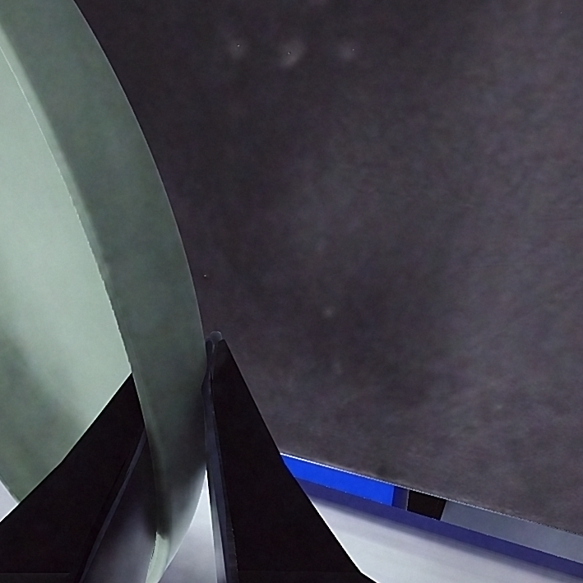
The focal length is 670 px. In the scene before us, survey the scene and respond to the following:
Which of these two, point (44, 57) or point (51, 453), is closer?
point (44, 57)

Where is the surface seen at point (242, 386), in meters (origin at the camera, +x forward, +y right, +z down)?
(0.118, -0.009, 0.017)

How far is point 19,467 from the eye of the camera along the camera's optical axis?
8.89 inches

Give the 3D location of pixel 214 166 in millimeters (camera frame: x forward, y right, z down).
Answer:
(303, -36, -58)

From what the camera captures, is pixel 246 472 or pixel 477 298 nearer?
pixel 246 472

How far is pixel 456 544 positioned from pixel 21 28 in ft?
1.198

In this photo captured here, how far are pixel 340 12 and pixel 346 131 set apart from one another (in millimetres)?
48

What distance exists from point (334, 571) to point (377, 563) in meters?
0.344

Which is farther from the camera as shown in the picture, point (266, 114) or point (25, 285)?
point (266, 114)

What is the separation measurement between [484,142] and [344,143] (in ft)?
0.185

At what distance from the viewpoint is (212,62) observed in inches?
10.98

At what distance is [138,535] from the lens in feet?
0.356

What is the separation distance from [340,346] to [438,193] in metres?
0.093

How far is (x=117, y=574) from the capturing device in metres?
0.099

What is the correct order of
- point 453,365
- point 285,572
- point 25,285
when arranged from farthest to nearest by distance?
point 453,365 → point 25,285 → point 285,572

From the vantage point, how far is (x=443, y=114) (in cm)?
26.8

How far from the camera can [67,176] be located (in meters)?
0.088

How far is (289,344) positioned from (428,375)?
7.0 centimetres

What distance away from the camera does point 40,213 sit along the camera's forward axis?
0.547 ft

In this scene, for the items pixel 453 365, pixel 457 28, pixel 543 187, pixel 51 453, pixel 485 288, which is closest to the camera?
pixel 51 453

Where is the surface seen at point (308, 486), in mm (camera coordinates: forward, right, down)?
(399, 9, 113)

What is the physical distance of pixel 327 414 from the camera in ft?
1.176

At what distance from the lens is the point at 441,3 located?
0.248 m
